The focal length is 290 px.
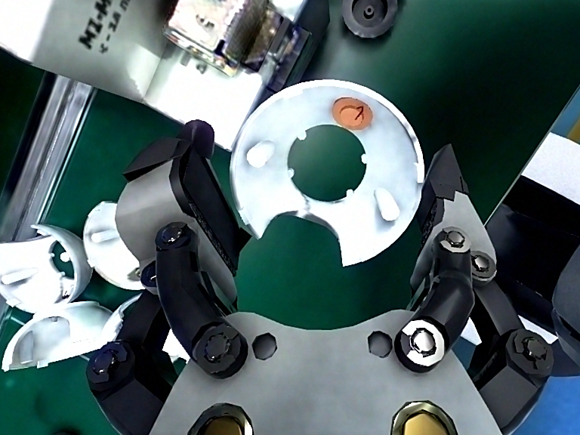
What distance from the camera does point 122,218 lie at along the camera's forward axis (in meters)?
0.084

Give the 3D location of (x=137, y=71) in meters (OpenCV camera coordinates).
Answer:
(-0.080, -0.079, 0.168)

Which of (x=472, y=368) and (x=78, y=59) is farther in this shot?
(x=78, y=59)

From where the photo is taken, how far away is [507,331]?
0.230 ft

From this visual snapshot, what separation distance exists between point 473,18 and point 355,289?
239 mm

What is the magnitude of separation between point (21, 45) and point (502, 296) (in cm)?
18.7

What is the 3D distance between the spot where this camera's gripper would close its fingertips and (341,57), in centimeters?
14.5

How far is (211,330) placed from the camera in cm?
6.3

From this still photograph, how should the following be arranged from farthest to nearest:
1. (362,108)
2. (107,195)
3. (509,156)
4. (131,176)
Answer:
(107,195) > (509,156) > (362,108) > (131,176)

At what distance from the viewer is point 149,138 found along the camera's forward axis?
0.880ft

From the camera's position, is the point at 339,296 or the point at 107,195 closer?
the point at 339,296

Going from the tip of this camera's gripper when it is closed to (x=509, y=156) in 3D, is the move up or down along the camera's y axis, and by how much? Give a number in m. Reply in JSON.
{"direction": "up", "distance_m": 0.022}

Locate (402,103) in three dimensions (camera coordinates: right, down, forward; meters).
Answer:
(0.093, -0.093, 0.222)

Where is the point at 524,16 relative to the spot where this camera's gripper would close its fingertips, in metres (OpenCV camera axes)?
(0.163, -0.126, 0.069)

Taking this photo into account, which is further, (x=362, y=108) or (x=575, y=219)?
(x=575, y=219)

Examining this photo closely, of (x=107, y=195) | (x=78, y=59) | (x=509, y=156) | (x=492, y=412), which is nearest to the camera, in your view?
(x=492, y=412)

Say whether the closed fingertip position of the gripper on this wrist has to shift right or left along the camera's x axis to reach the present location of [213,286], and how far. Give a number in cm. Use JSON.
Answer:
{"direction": "left", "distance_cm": 3.6}

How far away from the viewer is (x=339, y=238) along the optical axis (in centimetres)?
13.9

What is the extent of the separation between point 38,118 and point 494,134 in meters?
0.388

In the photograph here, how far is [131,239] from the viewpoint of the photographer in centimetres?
8.7

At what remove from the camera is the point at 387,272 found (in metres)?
0.246

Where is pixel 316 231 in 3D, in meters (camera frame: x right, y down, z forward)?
(0.026, 0.012, 0.253)

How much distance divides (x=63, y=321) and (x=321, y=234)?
0.250 m

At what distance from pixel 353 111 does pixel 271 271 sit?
18.3 centimetres

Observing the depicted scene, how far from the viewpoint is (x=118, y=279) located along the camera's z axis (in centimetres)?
25.9

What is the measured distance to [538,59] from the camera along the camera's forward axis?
0.649 feet

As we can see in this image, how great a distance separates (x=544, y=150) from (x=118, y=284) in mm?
888
